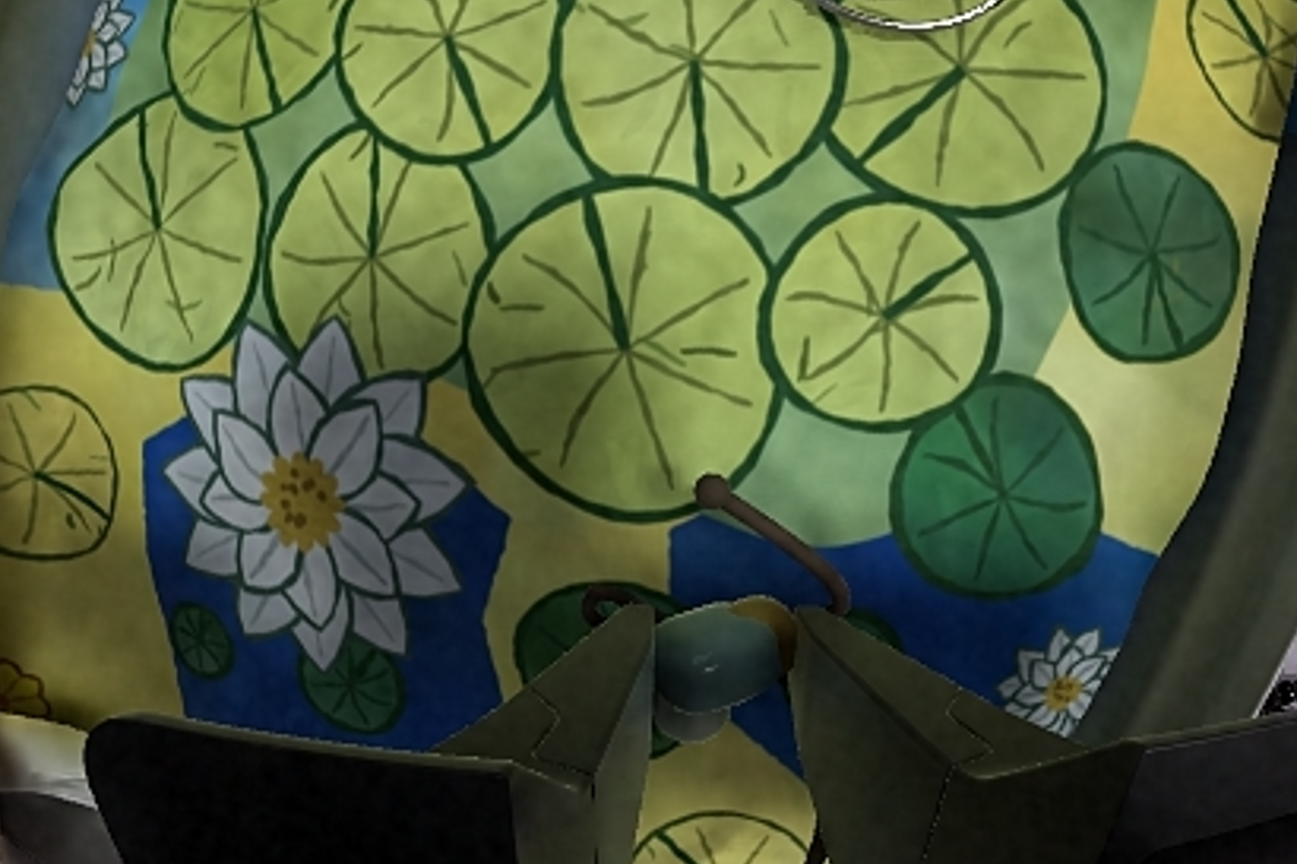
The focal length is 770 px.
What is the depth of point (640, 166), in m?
0.12
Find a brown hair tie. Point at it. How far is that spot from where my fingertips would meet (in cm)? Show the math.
Where the fingertips would meet: at (710, 640), depth ≈ 11.0 cm
Brown hair tie: at (729, 644), depth ≈ 9.8 cm
Ahead = object depth − fingertip depth = 9.8 − 11.0 = -1.2 cm
Right of the fingertips ≈ 0.2 cm
Down from the fingertips ≈ -0.3 cm
Straight-line distance = √(ahead² + right² + down²) = √((-1.2)² + 0.2² + (-0.3)²) = 1.3 cm
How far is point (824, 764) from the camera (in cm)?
8.8
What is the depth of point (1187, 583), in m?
0.12
